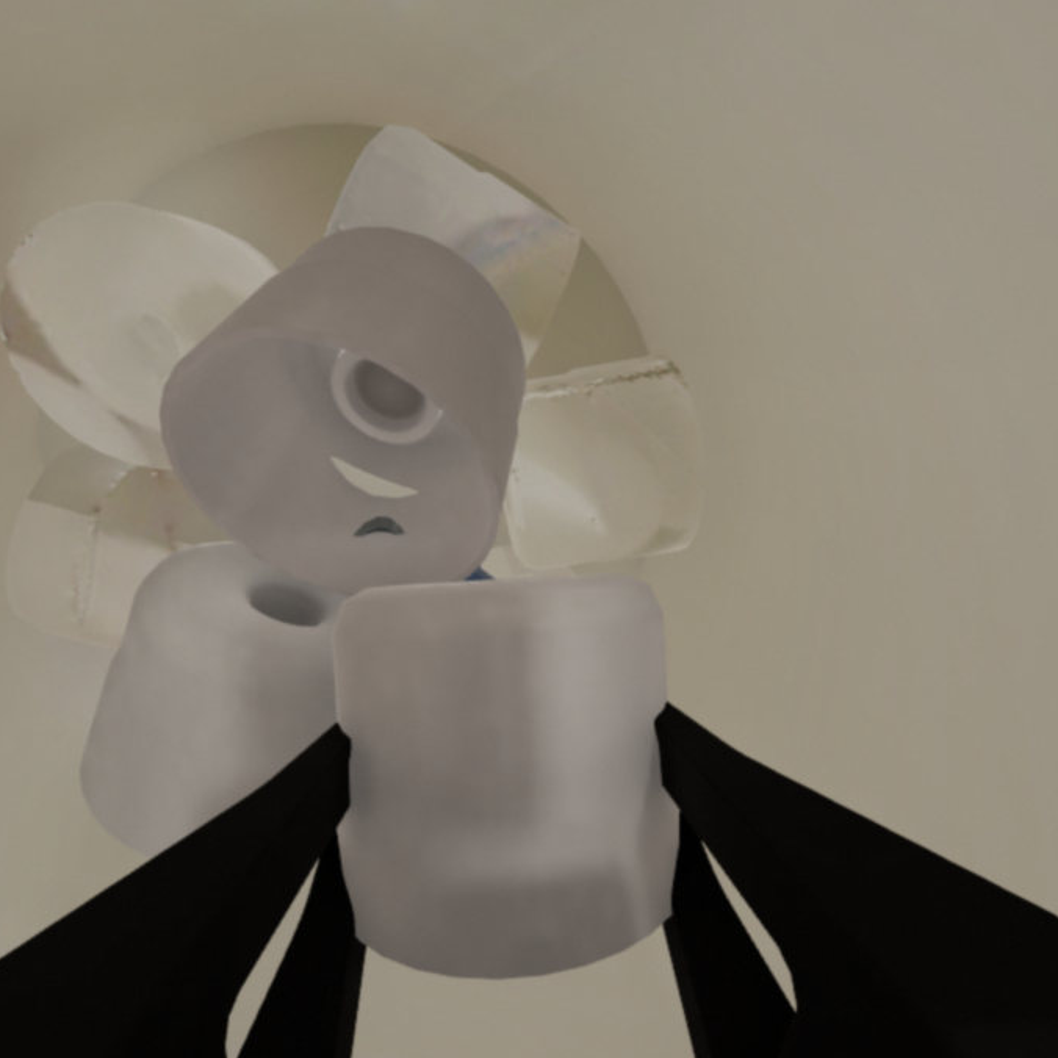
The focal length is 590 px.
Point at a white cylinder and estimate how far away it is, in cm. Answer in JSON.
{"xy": [415, 356], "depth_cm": 9.0}
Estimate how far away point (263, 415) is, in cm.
13.1
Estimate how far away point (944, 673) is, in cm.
11.2
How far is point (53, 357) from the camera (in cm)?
13.0
